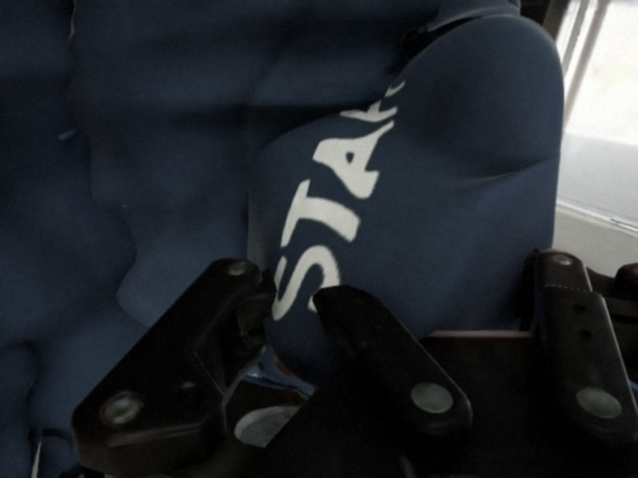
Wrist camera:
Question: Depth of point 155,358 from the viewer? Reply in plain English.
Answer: The photo places point 155,358 at a depth of 86 mm.

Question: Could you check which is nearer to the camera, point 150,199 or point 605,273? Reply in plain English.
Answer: From the camera's viewpoint, the closer of point 150,199 and point 605,273 is point 150,199.

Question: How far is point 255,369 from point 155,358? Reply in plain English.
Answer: A straight line from point 255,369 to point 155,358 would be 158 mm long.

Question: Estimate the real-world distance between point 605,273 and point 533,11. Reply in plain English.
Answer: The segment joining point 605,273 and point 533,11 has a length of 842 mm.

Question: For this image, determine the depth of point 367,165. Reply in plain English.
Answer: The photo places point 367,165 at a depth of 134 mm.

